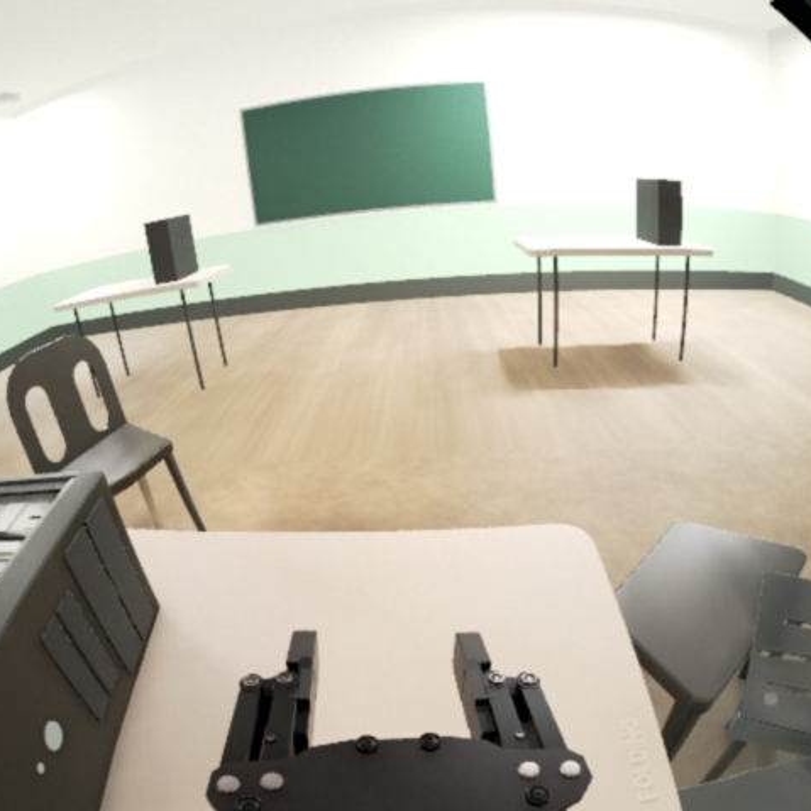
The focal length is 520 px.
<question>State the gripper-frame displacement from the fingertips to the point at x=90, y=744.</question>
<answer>left: 21.7cm; down: 19.9cm; forward: 10.0cm</answer>
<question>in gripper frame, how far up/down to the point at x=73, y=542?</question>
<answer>down: 6.1cm</answer>
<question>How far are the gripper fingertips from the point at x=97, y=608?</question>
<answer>31.6cm</answer>
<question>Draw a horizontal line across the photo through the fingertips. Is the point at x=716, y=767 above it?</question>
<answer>no</answer>
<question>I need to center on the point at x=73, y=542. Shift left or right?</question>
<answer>left</answer>
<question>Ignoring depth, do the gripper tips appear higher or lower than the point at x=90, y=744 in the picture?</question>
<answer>higher</answer>
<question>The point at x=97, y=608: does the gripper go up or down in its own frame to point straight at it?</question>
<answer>down</answer>
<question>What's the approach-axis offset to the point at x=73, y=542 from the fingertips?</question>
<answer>18.3cm</answer>
